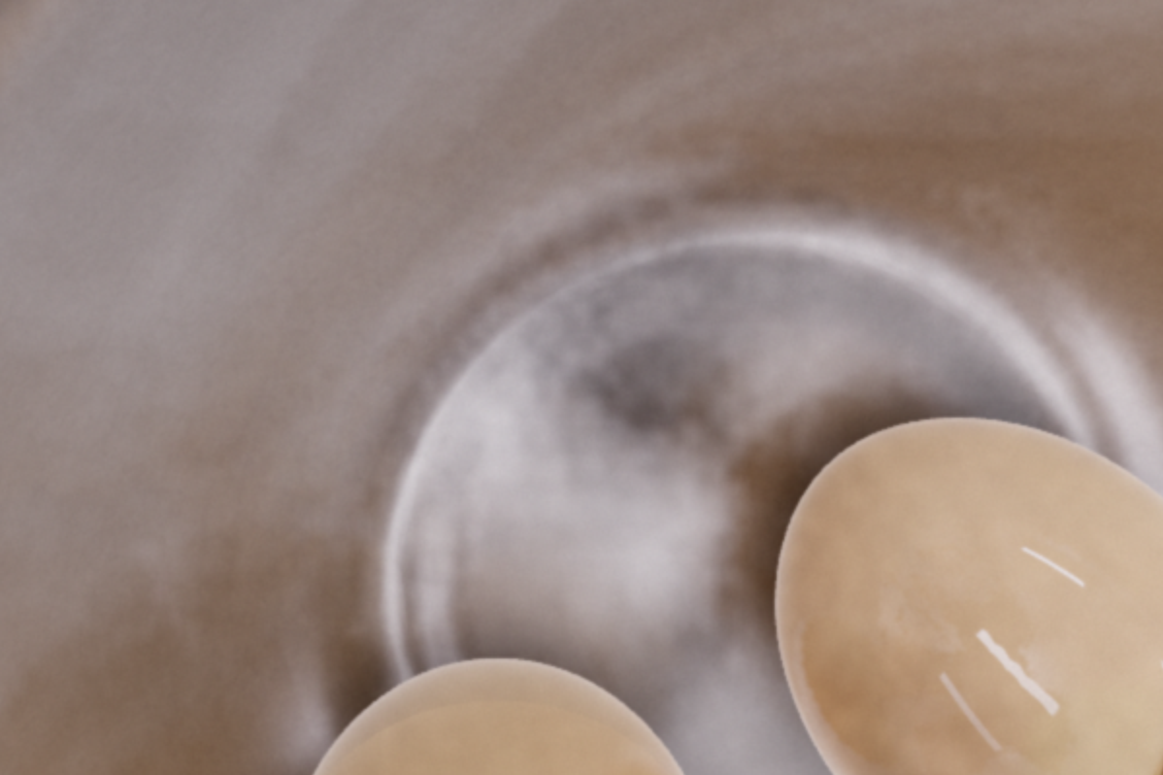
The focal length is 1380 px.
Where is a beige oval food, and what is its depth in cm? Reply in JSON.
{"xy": [942, 645], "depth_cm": 12.7}
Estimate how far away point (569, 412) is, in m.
0.161
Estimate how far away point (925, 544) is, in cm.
12.8
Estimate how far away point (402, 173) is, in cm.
14.2
